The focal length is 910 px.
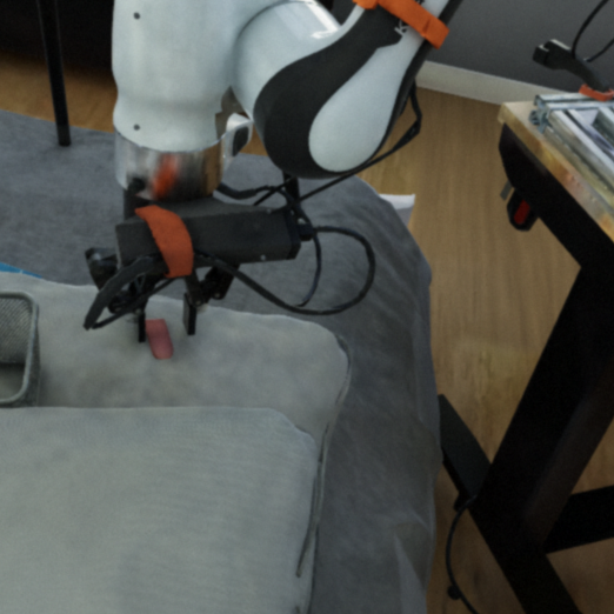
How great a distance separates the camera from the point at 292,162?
64.4cm

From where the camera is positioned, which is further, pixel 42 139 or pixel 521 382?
pixel 521 382

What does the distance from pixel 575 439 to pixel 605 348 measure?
16.6 centimetres

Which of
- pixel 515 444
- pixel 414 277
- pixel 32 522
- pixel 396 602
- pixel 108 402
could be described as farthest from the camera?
pixel 414 277

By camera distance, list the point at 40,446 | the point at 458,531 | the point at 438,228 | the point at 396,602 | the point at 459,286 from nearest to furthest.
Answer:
1. the point at 40,446
2. the point at 396,602
3. the point at 458,531
4. the point at 459,286
5. the point at 438,228

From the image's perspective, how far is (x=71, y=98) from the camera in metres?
2.52

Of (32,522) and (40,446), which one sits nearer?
(32,522)

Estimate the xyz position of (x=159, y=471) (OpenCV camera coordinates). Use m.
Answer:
(-0.103, 0.115, 0.635)

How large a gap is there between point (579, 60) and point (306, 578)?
0.84 meters

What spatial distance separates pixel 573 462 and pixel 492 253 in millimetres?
1100

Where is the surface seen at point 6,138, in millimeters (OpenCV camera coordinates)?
(-486, -273, 1479)

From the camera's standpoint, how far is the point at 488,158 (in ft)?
8.73

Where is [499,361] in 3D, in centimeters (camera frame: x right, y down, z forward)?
(42.2, 12.0, 200.0)

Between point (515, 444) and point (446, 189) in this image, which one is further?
point (446, 189)

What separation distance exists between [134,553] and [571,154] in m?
0.80

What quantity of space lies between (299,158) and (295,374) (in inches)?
12.31

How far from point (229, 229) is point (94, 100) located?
197.3cm

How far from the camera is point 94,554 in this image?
1.910 ft

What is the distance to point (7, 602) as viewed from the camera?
556 mm

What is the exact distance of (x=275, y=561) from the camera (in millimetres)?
638

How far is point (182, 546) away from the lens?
604 mm

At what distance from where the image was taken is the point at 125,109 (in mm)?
684

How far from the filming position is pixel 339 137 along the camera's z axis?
2.053ft
